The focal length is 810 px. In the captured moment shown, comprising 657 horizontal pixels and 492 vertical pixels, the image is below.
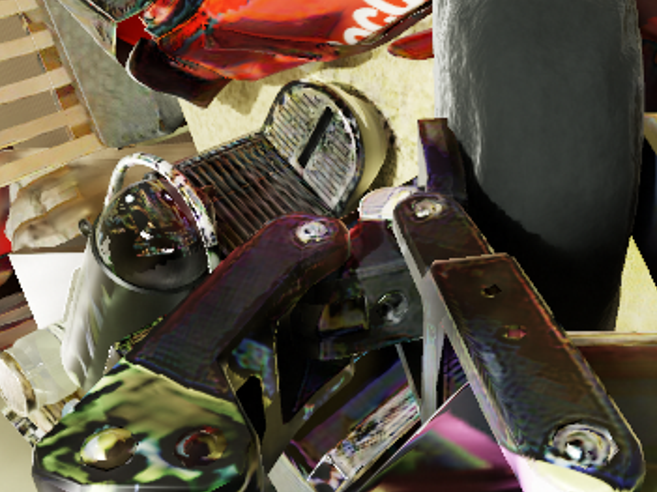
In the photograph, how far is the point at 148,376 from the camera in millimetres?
96

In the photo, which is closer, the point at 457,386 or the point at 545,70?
the point at 457,386

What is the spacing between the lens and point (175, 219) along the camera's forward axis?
1.729 feet

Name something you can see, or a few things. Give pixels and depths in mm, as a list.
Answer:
- wooden chair [98,118]: 1323 mm

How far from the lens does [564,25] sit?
0.14 m

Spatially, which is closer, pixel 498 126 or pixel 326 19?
pixel 498 126

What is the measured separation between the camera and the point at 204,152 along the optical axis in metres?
0.62

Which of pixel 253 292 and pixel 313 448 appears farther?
pixel 313 448

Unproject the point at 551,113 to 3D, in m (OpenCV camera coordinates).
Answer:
(0.037, -0.022, 0.132)

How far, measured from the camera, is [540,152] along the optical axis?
0.13 meters

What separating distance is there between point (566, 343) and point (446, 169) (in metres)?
0.06

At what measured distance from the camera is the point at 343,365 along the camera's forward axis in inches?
5.17

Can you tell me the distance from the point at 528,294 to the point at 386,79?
535 mm

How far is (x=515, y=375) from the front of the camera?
8.5 cm

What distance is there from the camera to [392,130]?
2.075ft

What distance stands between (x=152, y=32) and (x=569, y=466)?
1.946 feet

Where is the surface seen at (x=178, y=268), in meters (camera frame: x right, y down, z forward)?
(-0.096, 0.014, 0.530)
